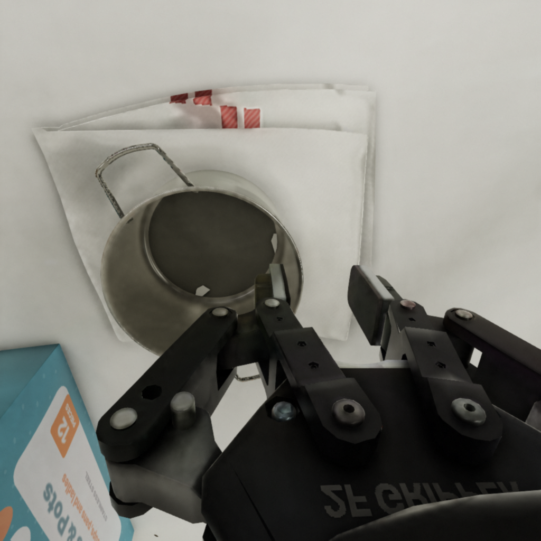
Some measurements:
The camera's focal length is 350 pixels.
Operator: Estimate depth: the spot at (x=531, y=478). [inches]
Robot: 2.7
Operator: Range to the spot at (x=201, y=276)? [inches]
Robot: 8.9
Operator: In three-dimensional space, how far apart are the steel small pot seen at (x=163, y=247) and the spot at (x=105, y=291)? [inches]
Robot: 2.5
